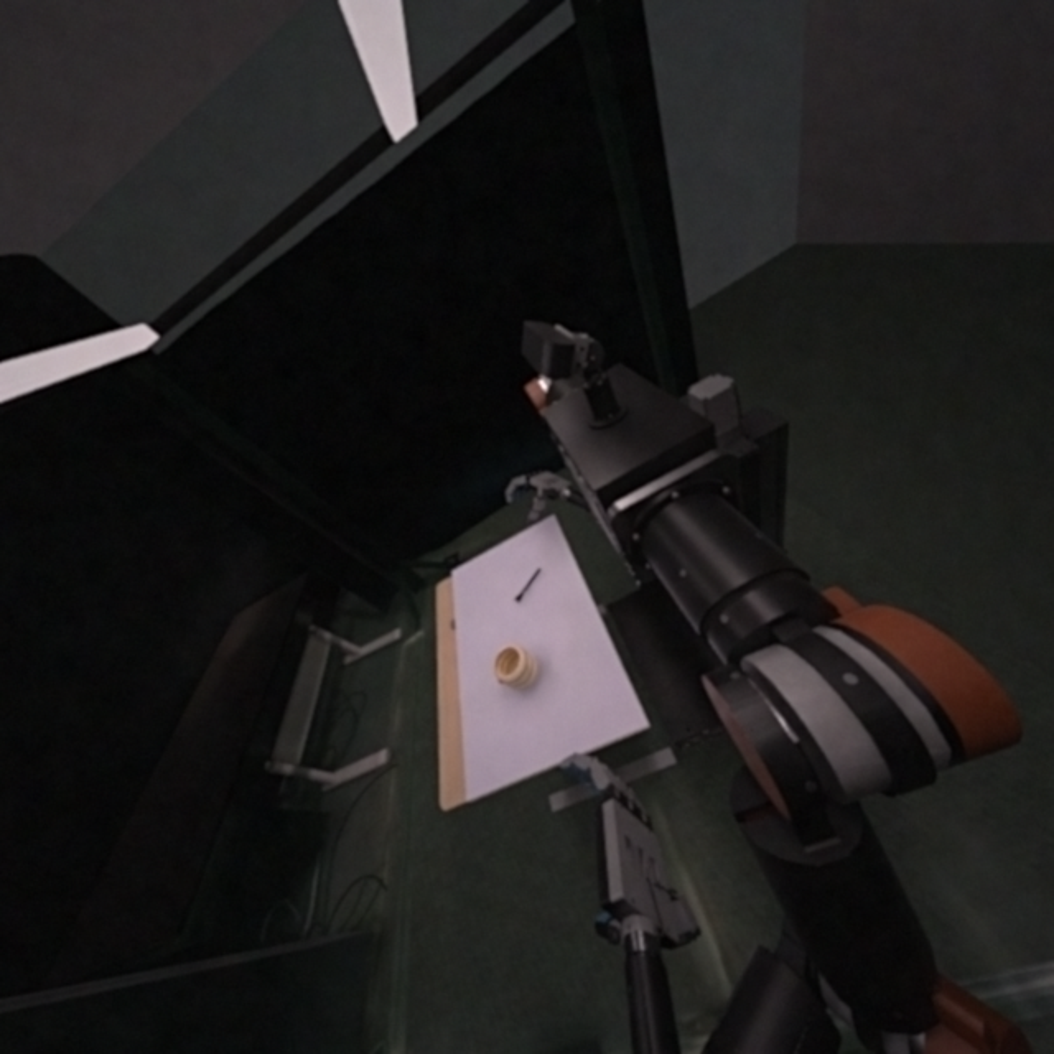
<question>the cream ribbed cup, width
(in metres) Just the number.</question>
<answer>0.129</answer>
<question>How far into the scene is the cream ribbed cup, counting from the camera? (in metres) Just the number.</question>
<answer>0.906</answer>
